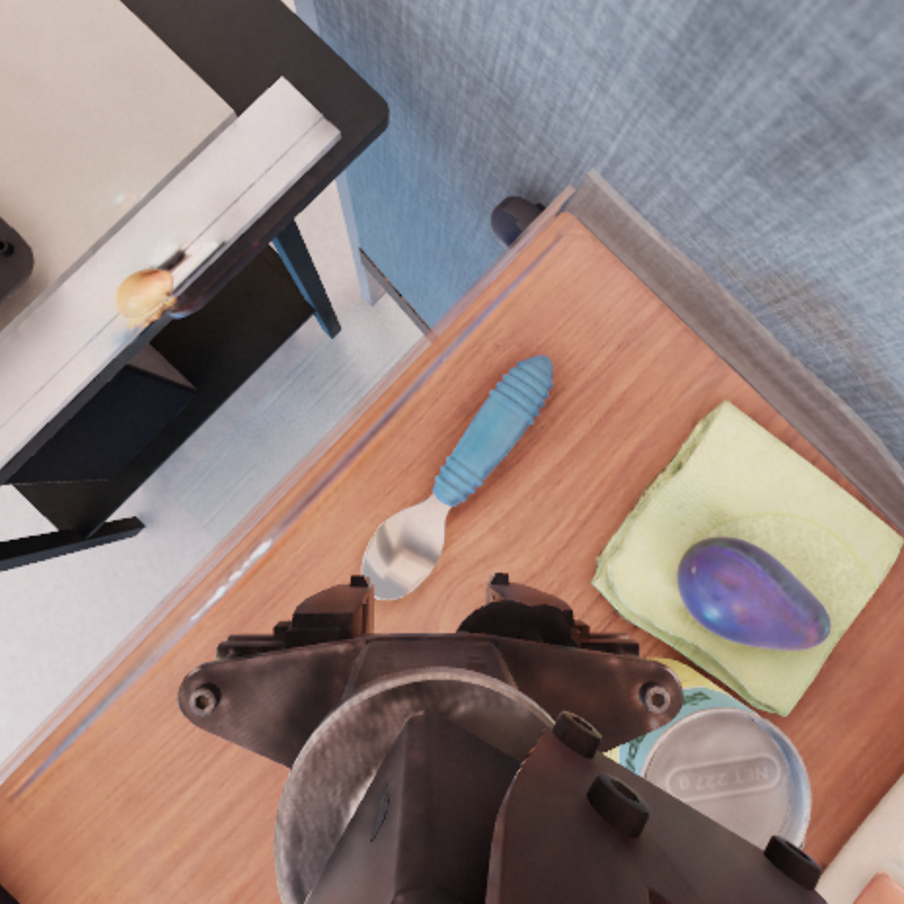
[INFO] claw tip to the blue-handled spoon at [511, 410] distance (inches): 4.1
[INFO] claw tip to the purple egg-shaped toy at [706, 575] distance (inches): 4.7
[INFO] claw tip to the surface at [544, 168] distance (inches): 9.1
[INFO] claw tip to the surface at [521, 119] distance (inches): 9.2
